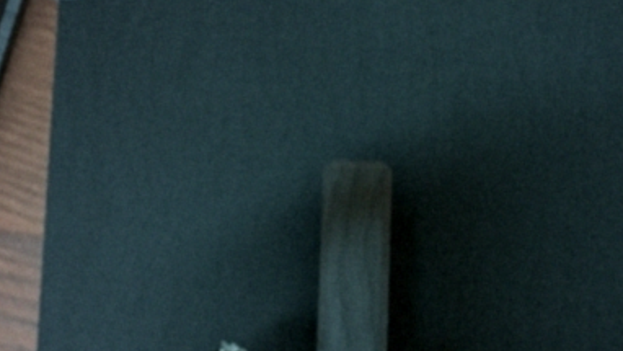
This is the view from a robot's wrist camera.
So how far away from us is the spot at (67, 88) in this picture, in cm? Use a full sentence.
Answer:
The spot at (67, 88) lies at roughly 12.6 centimeters from the camera.
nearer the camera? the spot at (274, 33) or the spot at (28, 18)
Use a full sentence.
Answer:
Comparing the spot at (274, 33) with the spot at (28, 18), the nearer to the camera is the spot at (274, 33).
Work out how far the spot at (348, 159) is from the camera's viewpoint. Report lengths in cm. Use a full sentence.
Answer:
Looking through the camera, the spot at (348, 159) is about 11.8 centimeters away.
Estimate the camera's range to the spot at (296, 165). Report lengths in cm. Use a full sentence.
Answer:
The distance between the lens and the spot at (296, 165) is 11.9 centimeters.
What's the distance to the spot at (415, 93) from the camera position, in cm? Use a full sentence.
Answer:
From the viewpoint of this photo, the spot at (415, 93) is 11.8 centimeters away.
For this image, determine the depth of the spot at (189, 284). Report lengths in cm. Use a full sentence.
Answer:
In camera coordinates, the spot at (189, 284) has a depth of 11.8 centimeters.
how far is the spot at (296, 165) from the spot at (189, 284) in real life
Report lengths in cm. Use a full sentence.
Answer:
As the crow flies, the spot at (189, 284) to the spot at (296, 165) is 3.5 centimeters.
